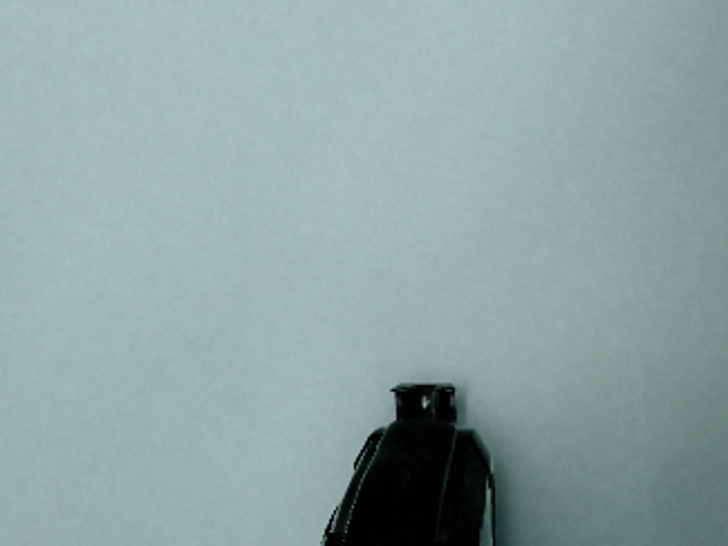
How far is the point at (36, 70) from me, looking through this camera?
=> ~285 mm
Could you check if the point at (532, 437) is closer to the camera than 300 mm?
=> yes
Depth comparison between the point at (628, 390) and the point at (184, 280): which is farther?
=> the point at (184, 280)
